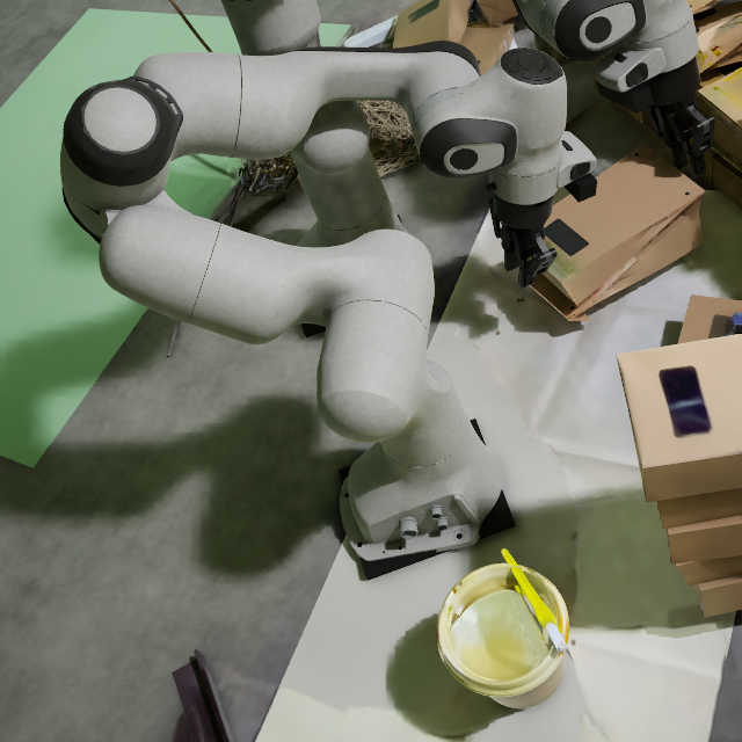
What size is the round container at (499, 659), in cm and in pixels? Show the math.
Real size: about 15.3 cm
Opposite edges: (449, 592), (563, 673)
Apparent size = sqrt((563 - 449)^2 + (673 - 592)^2) = 140 px
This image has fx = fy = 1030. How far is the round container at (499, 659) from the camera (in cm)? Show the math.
Depth = focal length * real size / apparent size = 1030 * 15.3 / 140 = 112.6 cm
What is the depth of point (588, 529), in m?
1.284
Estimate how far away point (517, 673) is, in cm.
108.7
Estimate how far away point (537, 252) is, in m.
1.330
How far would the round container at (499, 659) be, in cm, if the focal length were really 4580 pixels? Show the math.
Depth = focal length * real size / apparent size = 4580 * 15.3 / 140 = 500.5 cm
